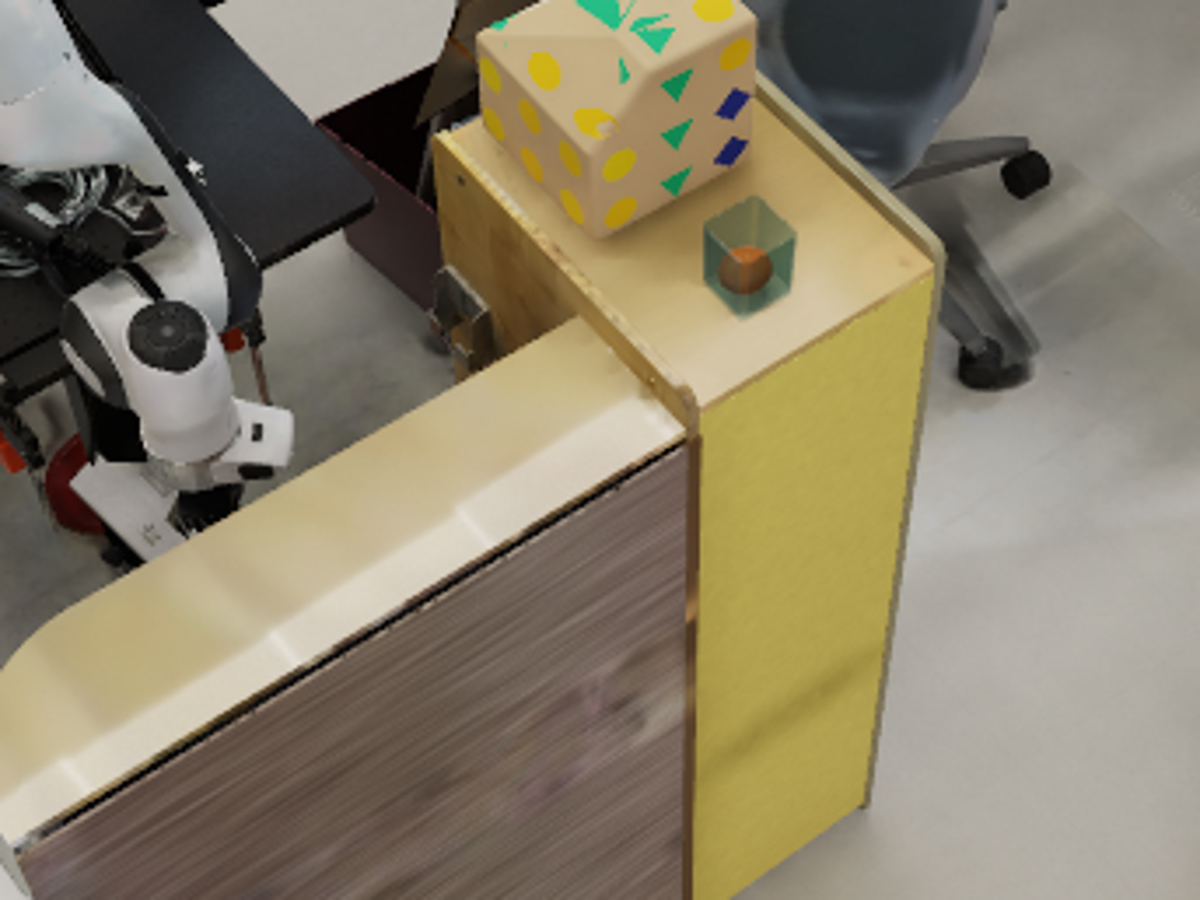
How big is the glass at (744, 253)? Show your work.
True size ≈ 9.4 cm
Edge pixels: (710, 219), (786, 295)
Size in pixels = √((786 − 710)² + (295 − 219)²) = 107 px
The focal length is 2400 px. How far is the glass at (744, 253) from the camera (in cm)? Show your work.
Depth = focal length × true size ÷ size in pixels = 2400 × 9.4 ÷ 107 = 210.8 cm
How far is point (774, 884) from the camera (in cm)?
279.4
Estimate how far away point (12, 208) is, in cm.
242.7
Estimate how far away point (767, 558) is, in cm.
224.4
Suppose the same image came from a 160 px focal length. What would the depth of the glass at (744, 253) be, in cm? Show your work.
Depth = focal length × true size ÷ size in pixels = 160 × 9.4 ÷ 107 = 14.1 cm
